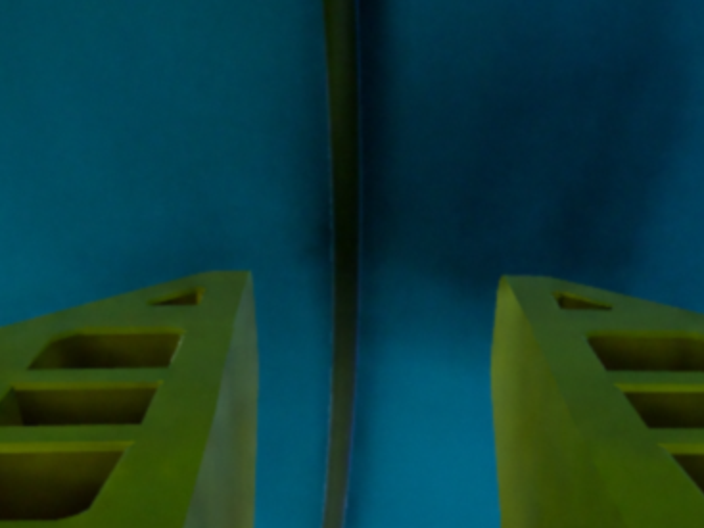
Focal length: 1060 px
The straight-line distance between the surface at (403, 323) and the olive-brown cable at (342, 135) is 3.2 centimeters.
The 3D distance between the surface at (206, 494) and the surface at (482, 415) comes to 7.6 centimeters.
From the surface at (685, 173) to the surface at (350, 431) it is 5.3 centimeters.
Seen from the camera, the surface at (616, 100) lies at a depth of 10.2 centimeters.
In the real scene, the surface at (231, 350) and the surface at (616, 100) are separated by 4.5 centimeters, point to point.
